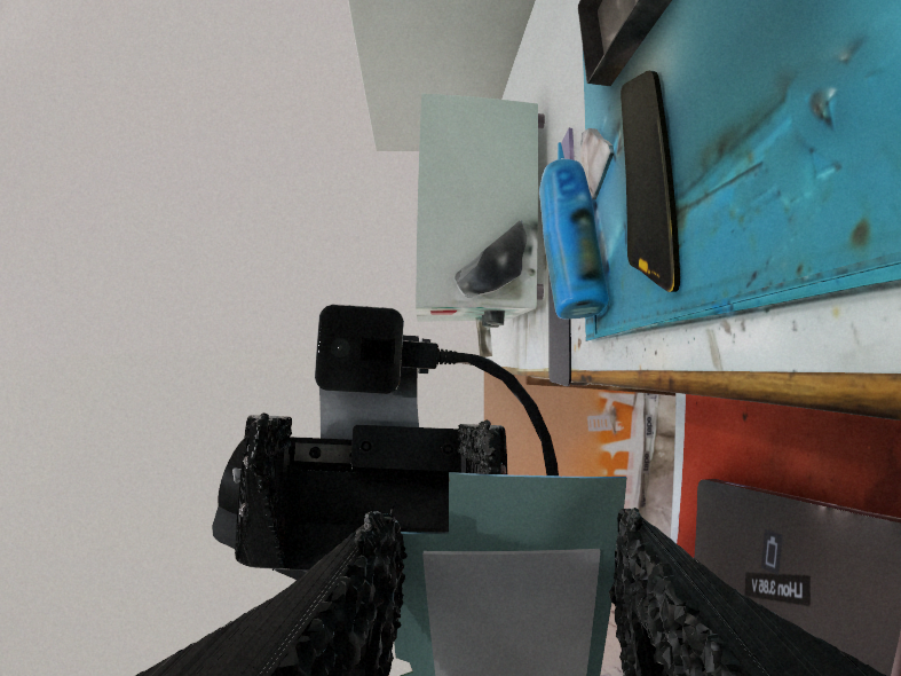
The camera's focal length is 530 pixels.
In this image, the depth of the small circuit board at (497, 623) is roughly 103 mm.
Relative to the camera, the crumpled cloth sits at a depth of 354 mm.
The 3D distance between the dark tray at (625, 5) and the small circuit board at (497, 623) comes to 370 mm.
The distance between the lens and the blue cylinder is 354 mm.
